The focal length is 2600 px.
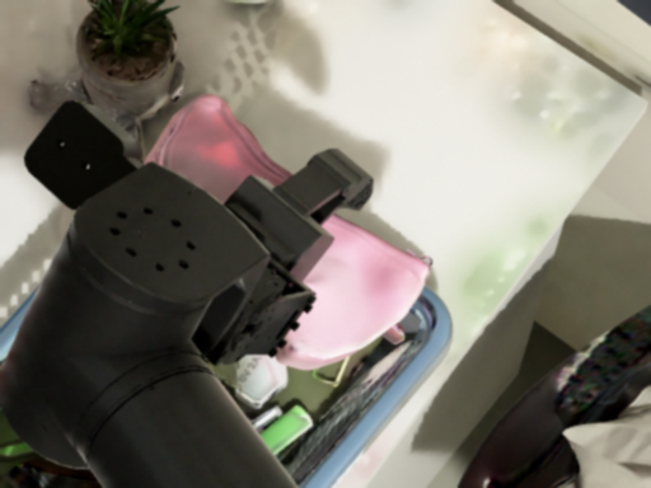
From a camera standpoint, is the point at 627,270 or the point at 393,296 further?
the point at 627,270

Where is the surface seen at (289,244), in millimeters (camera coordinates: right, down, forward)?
(-20, 0, 1427)

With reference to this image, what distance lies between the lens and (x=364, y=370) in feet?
5.54

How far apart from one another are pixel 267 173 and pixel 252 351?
204 millimetres

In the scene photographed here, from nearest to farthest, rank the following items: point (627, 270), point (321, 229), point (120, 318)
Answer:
point (120, 318), point (321, 229), point (627, 270)

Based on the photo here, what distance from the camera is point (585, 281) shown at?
2.19 metres

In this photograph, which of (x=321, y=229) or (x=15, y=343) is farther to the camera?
(x=321, y=229)

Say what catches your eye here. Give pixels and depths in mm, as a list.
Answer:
- slim rounded stick (276, 412): 1656 mm

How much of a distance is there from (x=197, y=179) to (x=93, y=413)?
353 mm

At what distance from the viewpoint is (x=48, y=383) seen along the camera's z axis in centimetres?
124.6

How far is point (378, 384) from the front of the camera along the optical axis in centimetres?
162.2

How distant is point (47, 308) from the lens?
1.24m

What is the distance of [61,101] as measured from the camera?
1.73 metres

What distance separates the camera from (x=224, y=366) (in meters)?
1.65

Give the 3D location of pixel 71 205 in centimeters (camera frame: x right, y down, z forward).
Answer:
(-13.8, -2.1, 141.7)

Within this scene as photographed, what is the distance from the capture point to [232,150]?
1.55 m

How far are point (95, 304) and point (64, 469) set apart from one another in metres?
0.43

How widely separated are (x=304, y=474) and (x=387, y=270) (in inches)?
6.09
